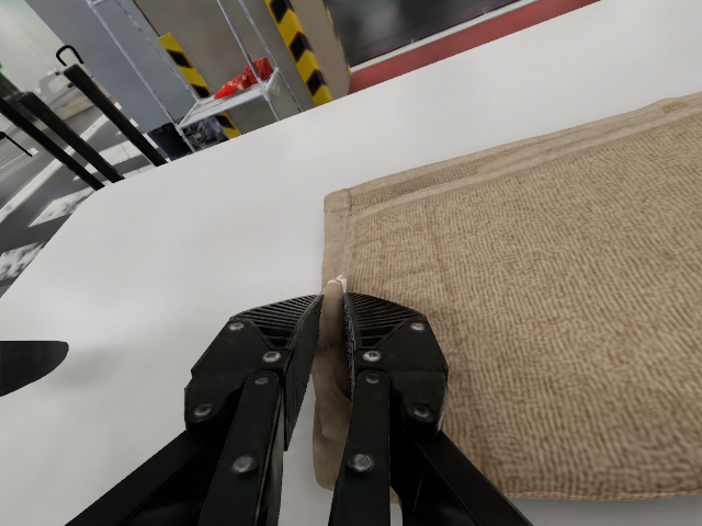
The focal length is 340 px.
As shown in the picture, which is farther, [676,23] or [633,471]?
[676,23]

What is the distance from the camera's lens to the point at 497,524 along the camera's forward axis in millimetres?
54

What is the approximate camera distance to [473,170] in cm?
21.0

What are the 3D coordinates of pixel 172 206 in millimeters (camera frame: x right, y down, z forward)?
(-201, -64, 383)

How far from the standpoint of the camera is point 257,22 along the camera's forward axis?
1674 millimetres

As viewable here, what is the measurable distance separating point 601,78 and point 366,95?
210 mm

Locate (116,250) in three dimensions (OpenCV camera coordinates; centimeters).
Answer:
(-25.5, -1.4, 36.9)

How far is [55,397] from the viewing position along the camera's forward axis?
0.835 feet

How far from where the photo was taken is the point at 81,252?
0.40 meters

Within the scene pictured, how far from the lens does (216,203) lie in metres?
0.35

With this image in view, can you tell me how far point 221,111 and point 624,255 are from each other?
183.9 centimetres

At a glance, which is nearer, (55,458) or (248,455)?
(248,455)

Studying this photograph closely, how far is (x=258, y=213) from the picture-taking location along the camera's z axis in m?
0.30

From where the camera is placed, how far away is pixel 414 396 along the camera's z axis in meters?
0.08

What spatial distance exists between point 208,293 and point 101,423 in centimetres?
10.5

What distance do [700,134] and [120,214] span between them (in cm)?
53.1

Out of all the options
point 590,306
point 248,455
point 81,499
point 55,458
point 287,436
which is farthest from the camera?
point 55,458

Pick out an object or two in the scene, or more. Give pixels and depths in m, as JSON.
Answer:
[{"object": "rack", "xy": [214, 105], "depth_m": 1.741}, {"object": "post", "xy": [134, 135], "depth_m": 1.670}, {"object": "red bag", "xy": [230, 89], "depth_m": 1.697}]
